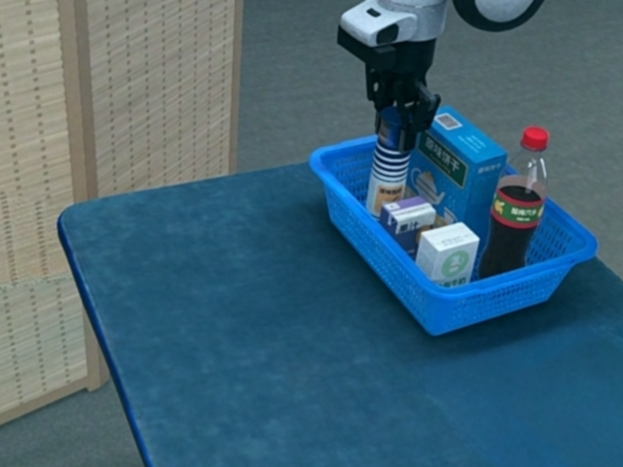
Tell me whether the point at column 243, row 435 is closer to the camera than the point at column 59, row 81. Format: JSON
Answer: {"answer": true}
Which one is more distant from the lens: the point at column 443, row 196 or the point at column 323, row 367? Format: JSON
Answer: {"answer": "point at column 443, row 196"}
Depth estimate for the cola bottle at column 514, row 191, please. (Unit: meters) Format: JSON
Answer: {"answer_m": 1.17}
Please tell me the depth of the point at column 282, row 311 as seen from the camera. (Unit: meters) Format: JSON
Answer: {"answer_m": 1.22}
